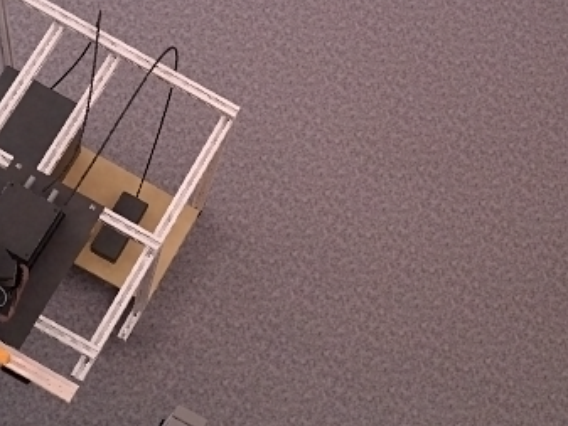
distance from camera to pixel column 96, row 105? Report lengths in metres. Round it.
around 2.5m

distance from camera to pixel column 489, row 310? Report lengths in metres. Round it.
around 2.5m

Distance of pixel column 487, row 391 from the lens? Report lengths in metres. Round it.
around 2.4m

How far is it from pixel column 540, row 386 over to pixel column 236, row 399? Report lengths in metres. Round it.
around 0.7m

